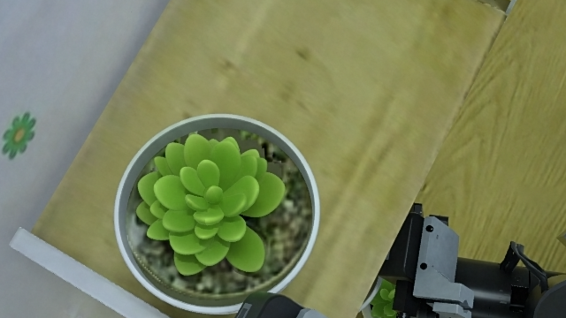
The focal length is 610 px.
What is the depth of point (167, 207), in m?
0.26
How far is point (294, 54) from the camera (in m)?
0.40
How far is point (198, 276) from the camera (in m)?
0.28
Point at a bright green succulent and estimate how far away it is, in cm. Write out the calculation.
Location: (220, 177)
Endpoints: (123, 256), (310, 169)
Span in pixels = √((310 − 123)² + (256 − 169)²) = 206 px
Real span ≈ 9.2 cm
Distance from the camera = focal length × real span / span in pixels = 610 × 9.2 / 206 = 27.2 cm
